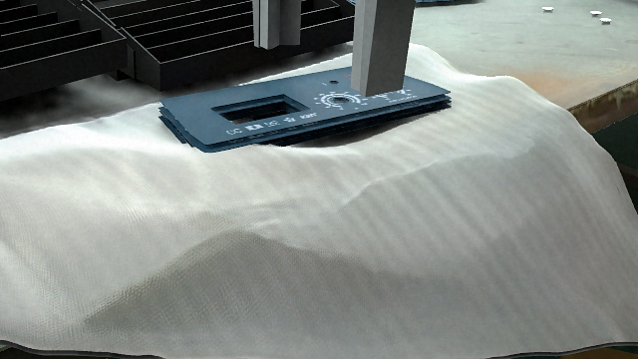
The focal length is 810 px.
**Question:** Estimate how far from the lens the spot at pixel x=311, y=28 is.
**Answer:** ~48.1 cm

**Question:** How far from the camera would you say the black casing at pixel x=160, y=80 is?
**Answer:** ~43.2 cm

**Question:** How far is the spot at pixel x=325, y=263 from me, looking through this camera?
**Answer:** ~31.4 cm

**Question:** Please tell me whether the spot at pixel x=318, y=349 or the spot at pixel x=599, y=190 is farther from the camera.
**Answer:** the spot at pixel x=599, y=190

